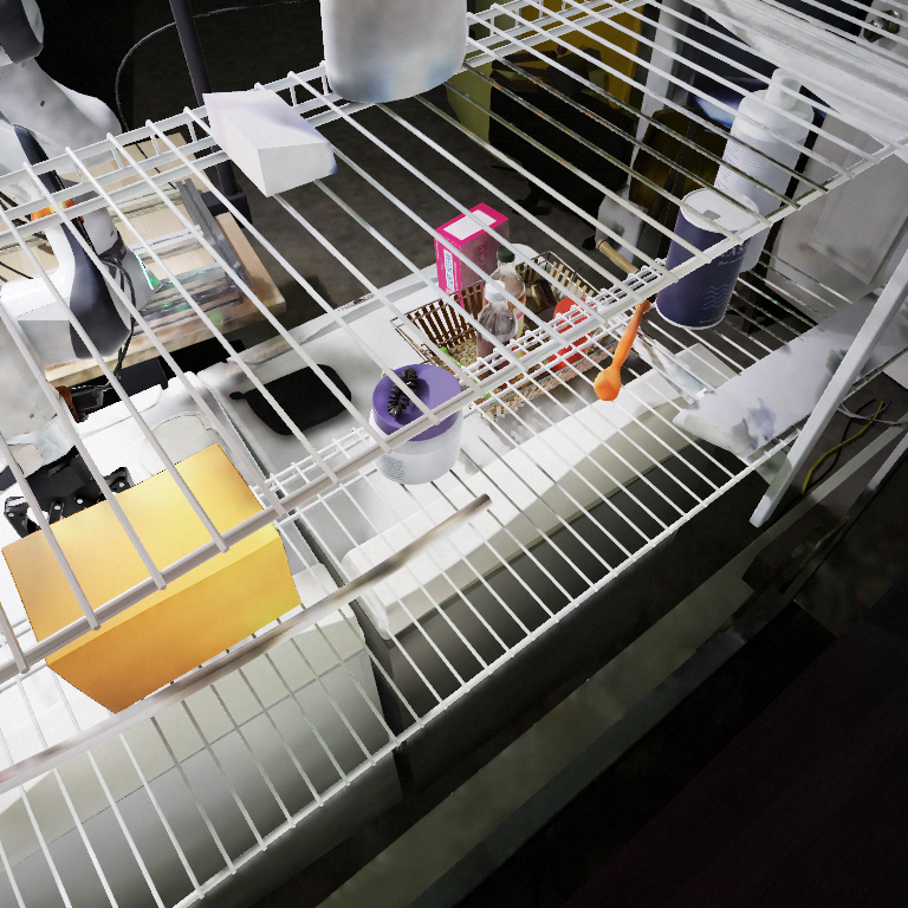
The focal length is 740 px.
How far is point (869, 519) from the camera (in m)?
1.49
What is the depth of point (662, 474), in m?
1.22
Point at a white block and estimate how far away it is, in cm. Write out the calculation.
Location: (277, 138)
Edges: (236, 164), (294, 110)
Size in the image = √((294 - 236)² + (164 - 110)²) = 79 px
Physical size ≈ 4.6 cm
Depth = focal length × physical size / size in the image = 740 × 4.6 / 79 = 43.1 cm
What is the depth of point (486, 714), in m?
1.59
